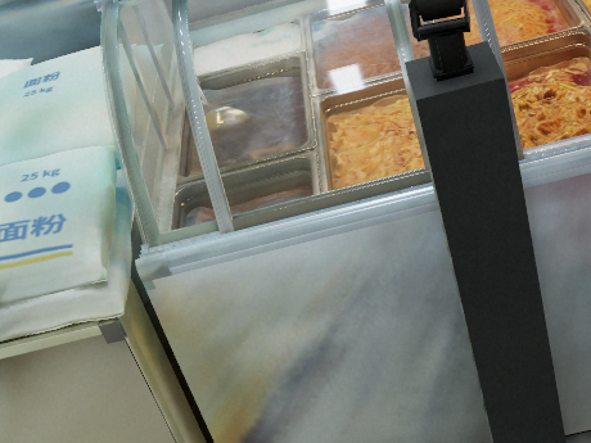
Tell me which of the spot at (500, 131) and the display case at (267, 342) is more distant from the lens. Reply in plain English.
Looks like the display case at (267, 342).
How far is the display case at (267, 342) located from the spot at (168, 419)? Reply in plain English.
approx 0.26 metres
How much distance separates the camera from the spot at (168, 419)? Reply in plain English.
2.11 metres from the camera.
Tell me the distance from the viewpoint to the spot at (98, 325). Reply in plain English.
Somewhere near 1.93 metres.
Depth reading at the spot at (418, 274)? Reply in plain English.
Maybe 1.99 metres.
